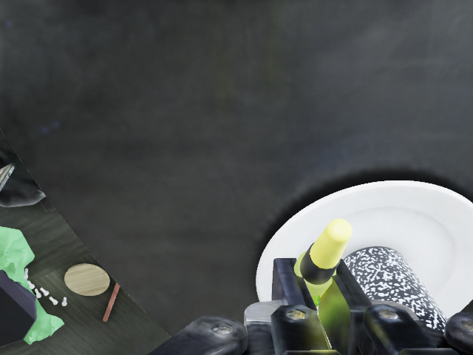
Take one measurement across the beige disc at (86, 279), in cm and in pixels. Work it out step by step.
True size ~ 12.3 cm
Endpoints: (64, 279), (109, 279)
Size in the image = 109 - 64 = 45 px
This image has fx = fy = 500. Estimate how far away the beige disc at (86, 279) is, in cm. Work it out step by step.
Depth = focal length * true size / size in the image = 500 * 12.3 / 45 = 136.7 cm
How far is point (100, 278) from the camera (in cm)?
139.7
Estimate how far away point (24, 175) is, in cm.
107.8
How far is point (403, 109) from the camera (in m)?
0.331
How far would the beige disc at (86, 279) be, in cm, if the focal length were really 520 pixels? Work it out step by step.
Depth = focal length * true size / size in the image = 520 * 12.3 / 45 = 142.1 cm
